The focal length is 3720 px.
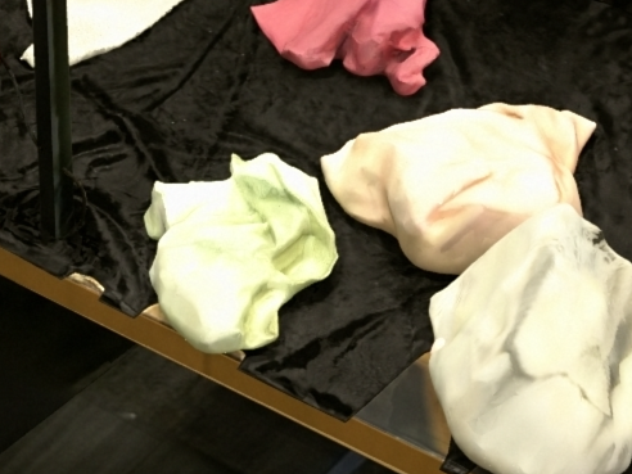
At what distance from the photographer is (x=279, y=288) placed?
3.279 m

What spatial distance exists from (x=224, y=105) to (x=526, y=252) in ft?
1.312

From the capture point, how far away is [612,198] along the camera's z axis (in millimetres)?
3407

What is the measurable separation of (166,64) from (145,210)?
0.646 feet

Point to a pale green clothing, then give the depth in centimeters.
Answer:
(220, 269), 326.4 centimeters

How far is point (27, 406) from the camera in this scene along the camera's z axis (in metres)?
4.400

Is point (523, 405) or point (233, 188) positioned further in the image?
point (233, 188)

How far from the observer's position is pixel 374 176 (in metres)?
3.354

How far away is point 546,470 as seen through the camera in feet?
10.243

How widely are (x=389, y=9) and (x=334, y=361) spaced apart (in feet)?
1.326

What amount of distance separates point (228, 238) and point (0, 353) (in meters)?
1.230

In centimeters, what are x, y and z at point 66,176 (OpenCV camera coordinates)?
(-22.1, -5.3, 329.7)

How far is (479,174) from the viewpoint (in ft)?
10.827

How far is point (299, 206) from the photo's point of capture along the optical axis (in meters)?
3.310

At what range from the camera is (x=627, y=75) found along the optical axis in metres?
3.527

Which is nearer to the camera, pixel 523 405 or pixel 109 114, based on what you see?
pixel 523 405

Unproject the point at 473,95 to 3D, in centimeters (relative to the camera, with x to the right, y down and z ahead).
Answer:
(14.8, -13.3, 350.3)
